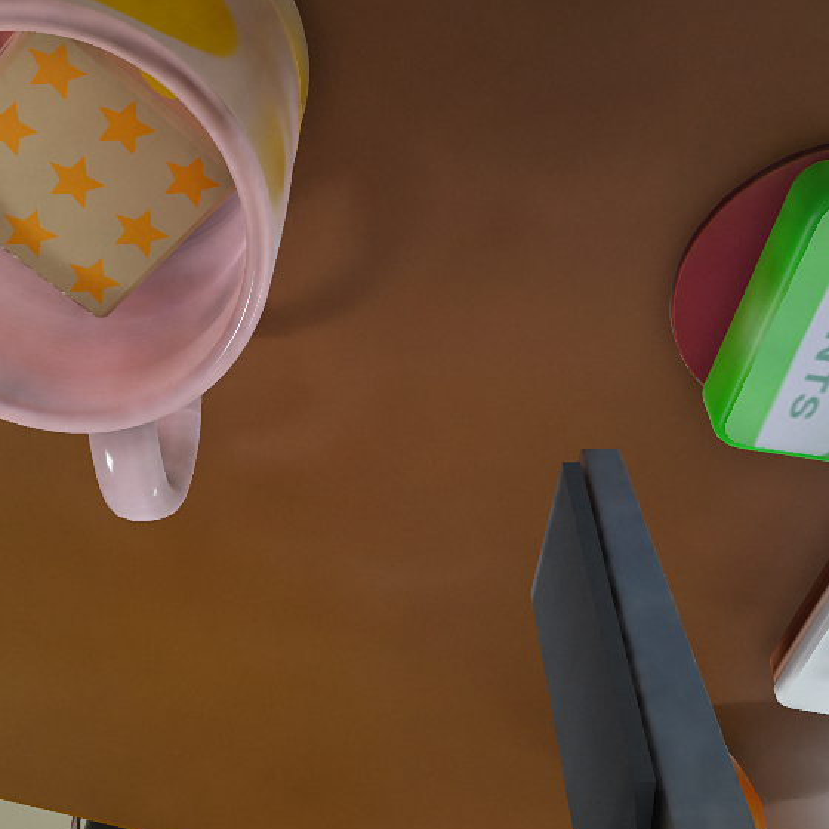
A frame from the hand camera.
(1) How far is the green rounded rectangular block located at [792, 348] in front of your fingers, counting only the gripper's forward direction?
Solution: Still 0.153 m.
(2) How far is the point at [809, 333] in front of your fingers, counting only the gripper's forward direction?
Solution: Still 0.154 m.
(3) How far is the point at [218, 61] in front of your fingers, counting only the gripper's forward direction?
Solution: Still 0.121 m.
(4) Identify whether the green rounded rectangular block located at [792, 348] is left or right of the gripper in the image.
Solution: Right, I think.
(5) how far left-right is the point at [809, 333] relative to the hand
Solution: Estimate: 0.145 m to the right.
